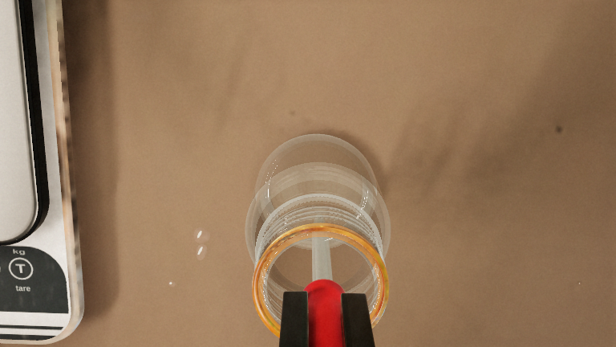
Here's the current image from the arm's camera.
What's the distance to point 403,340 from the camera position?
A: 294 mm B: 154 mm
A
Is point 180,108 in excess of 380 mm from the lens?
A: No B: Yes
A
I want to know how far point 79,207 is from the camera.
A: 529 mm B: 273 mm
B
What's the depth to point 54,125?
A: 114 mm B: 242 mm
B
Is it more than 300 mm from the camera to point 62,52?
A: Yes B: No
B
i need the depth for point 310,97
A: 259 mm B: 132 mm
A
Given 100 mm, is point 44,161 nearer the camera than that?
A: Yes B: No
B
